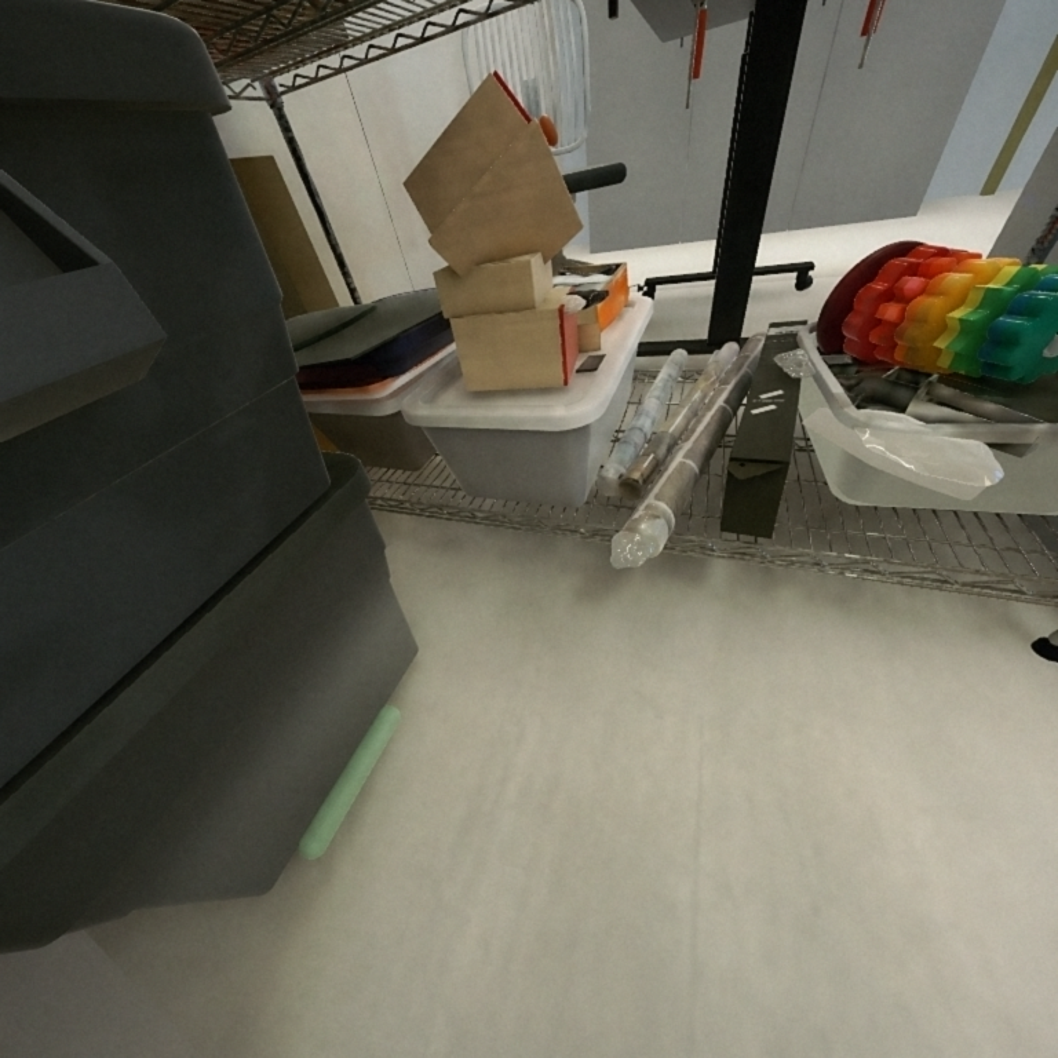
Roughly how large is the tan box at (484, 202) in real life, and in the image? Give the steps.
True span ≈ 18.1 cm
Opposite edges: (435, 251), (556, 131)
Span in the image = √((556 - 435)² + (251 - 131)²) = 170 px
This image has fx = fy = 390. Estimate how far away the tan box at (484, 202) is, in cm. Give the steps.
Distance from the camera = focal length · true span / span in the image = 390 · 18.1 / 170 = 41.5 cm
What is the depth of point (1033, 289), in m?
0.381
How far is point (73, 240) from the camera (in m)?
0.136
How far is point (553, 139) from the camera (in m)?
0.412
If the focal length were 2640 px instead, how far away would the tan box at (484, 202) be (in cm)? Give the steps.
Distance from the camera = focal length · true span / span in the image = 2640 · 18.1 / 170 = 281.1 cm
